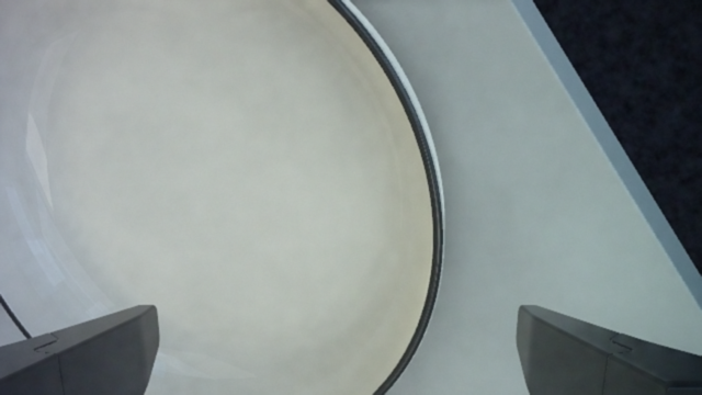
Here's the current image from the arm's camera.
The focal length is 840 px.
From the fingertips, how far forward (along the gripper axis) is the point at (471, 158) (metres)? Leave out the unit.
0.073

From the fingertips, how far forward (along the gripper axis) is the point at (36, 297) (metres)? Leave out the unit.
0.103

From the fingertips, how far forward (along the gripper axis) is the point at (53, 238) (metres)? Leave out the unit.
0.116

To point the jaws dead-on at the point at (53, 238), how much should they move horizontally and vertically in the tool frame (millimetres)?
left: 110, down: 33

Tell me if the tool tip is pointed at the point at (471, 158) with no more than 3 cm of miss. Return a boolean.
false

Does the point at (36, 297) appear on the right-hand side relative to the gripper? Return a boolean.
false

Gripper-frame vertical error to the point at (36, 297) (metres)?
down: 0.051

